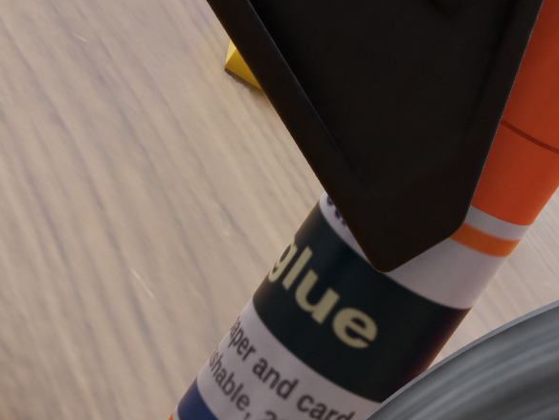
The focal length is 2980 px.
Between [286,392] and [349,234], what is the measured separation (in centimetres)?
2.4

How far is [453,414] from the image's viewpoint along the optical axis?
0.233 m

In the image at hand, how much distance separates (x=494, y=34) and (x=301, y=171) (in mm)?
259

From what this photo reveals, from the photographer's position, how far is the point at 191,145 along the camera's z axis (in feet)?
1.926

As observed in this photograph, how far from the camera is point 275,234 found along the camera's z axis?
57.0 centimetres

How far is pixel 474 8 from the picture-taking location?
35.5 centimetres

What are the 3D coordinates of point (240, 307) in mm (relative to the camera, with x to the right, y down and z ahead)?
(-7, 17, 525)

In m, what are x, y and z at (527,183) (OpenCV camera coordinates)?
(0.033, -0.004, 0.401)

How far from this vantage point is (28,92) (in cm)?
55.7

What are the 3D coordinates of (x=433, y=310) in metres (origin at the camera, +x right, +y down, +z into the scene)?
(0.021, 0.014, 0.407)

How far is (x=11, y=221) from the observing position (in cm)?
49.6

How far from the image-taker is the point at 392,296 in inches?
15.93

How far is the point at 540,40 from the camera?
393mm

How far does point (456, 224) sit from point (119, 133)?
20.4 centimetres

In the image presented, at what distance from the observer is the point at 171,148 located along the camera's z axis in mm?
578
